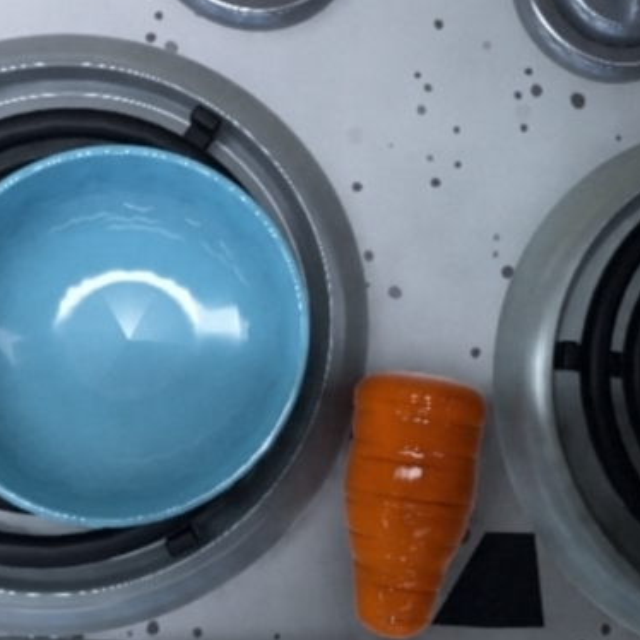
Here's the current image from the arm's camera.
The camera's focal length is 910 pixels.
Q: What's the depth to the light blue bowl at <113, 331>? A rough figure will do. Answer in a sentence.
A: The estimated depth of the light blue bowl at <113, 331> from the camera is 20 cm.
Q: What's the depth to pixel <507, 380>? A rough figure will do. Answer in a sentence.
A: The estimated depth of pixel <507, 380> from the camera is 22 cm.
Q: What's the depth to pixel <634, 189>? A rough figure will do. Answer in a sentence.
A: The estimated depth of pixel <634, 189> from the camera is 23 cm.
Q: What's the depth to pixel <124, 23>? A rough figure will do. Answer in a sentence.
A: The estimated depth of pixel <124, 23> from the camera is 22 cm.
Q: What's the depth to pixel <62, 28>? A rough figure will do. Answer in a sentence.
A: The estimated depth of pixel <62, 28> from the camera is 22 cm.
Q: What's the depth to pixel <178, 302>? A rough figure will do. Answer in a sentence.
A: The estimated depth of pixel <178, 302> from the camera is 20 cm.
